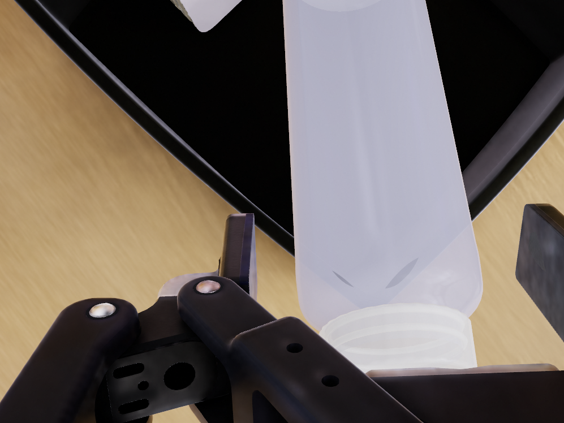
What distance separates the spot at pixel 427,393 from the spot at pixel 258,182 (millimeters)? It's about 178 millimetres.
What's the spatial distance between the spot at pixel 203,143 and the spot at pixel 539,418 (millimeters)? About 197 millimetres, straight-line.
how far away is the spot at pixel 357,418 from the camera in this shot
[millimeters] Looks like 79 millimetres.
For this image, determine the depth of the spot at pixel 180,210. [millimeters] Roughly 267 millimetres.
